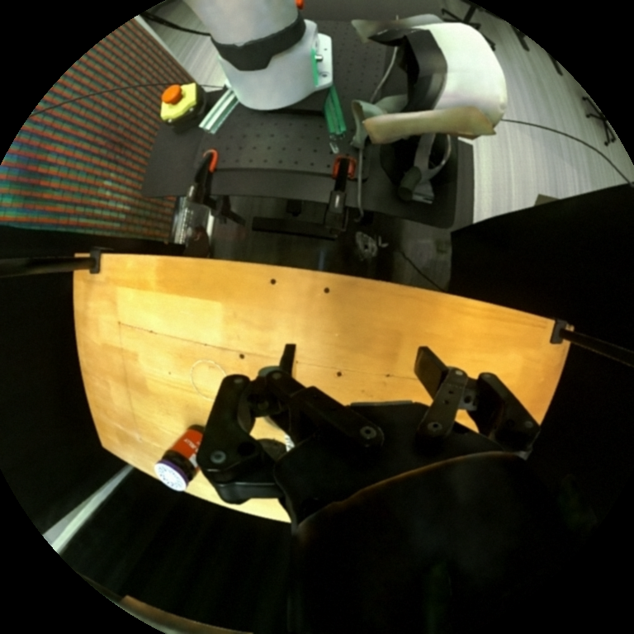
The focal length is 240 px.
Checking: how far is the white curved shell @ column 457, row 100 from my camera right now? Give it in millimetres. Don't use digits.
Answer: One hundred thirty-two millimetres
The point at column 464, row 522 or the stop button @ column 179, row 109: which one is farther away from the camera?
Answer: The stop button @ column 179, row 109
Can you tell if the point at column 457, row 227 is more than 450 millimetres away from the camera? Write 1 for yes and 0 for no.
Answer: 1
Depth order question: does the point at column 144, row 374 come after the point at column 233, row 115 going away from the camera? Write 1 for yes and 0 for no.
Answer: 1
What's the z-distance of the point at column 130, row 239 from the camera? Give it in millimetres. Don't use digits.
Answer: Seven hundred forty-three millimetres
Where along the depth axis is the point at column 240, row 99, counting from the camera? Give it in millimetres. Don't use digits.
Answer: Two hundred sixty-five millimetres
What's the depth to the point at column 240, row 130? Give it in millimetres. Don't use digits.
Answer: Three hundred sixteen millimetres
